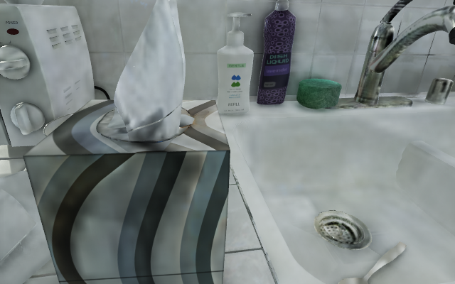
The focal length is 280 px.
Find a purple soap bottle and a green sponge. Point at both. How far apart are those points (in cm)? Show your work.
Purple soap bottle: at (276, 57), depth ~ 63.6 cm
Green sponge: at (320, 92), depth ~ 63.5 cm
Gap in the image plane ~ 12.6 cm
Depth gap = 63.6 - 63.5 = 0.1 cm
Total distance = sqrt(gap in the image plane**2 + depth gap**2) = sqrt(12.6**2 + 0.1**2) = 12.6 cm
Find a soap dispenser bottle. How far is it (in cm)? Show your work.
Pixel: (238, 101)
Edges: (234, 114), (236, 12)
Apparent size = sqrt((236 - 234)**2 + (114 - 12)**2) = 102 px
Real size ~ 20.1 cm
Distance from the camera = focal length * real size / apparent size = 280 * 20.1 / 102 = 55.2 cm
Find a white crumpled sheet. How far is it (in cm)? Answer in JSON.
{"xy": [138, 91], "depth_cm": 15.4}
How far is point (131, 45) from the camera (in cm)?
60.6
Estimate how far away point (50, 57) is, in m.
0.393
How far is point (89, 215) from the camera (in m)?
0.170
